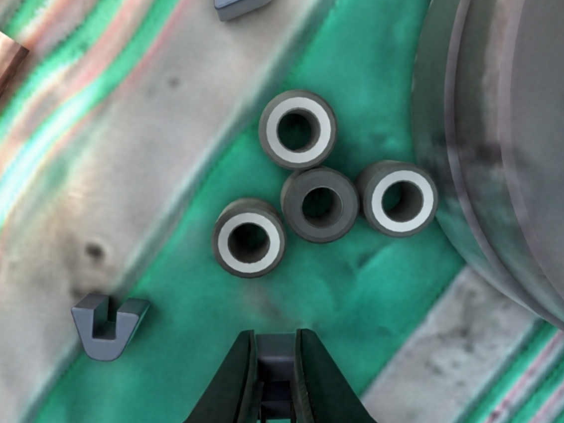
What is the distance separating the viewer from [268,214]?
98 mm

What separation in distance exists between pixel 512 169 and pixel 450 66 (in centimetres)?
2.7

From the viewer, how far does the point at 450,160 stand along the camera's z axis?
0.306 feet

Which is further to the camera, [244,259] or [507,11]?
[244,259]

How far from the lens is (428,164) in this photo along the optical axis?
0.346 ft

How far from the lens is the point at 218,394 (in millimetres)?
66

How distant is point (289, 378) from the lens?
0.275ft

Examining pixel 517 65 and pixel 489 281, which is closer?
pixel 517 65

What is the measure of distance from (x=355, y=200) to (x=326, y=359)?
39 mm

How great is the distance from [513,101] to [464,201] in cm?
2.6

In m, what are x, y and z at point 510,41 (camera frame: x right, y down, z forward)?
(0.041, -0.031, 0.074)

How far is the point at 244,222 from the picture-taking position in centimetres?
9.8

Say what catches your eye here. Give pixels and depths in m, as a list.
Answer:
- grey slider (94,306): 0.106 m
- roller weight (326,128): 0.095 m

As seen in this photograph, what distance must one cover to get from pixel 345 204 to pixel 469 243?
33 mm

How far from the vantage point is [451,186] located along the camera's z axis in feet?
0.316

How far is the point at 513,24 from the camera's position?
7.4 centimetres

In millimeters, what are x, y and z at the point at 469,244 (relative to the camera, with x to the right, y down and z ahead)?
(47, 8, 103)
